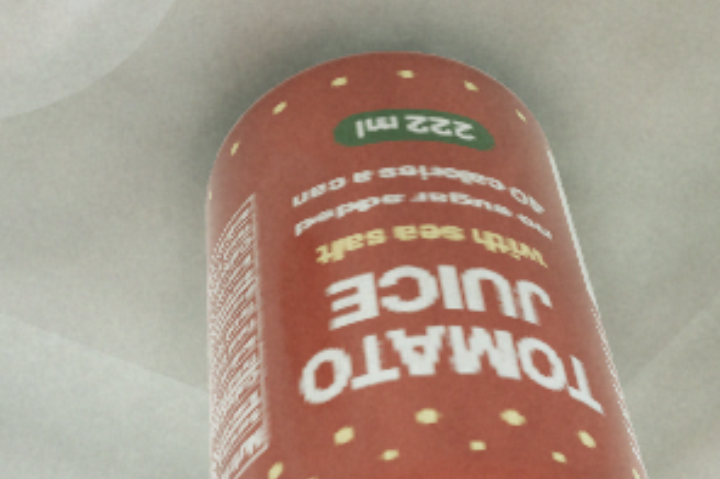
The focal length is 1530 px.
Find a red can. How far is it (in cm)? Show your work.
Location: (366, 190)
Edge pixels: (209, 444), (629, 418)
Size in pixels = √((629 - 209)² + (444 - 418)²) = 421 px
Actual size ≈ 5.3 cm
Distance from the camera = focal length × actual size / size in pixels = 1530 × 5.3 / 421 = 19.3 cm
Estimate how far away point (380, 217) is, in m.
0.20
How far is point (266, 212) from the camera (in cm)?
21.6
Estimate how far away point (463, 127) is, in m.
0.22
